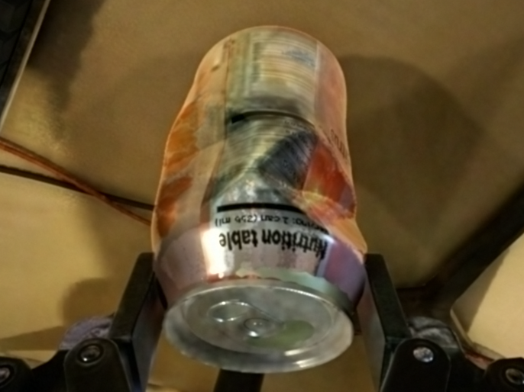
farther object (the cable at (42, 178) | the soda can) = cable
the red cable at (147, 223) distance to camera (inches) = 13.4
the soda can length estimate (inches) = 4.8
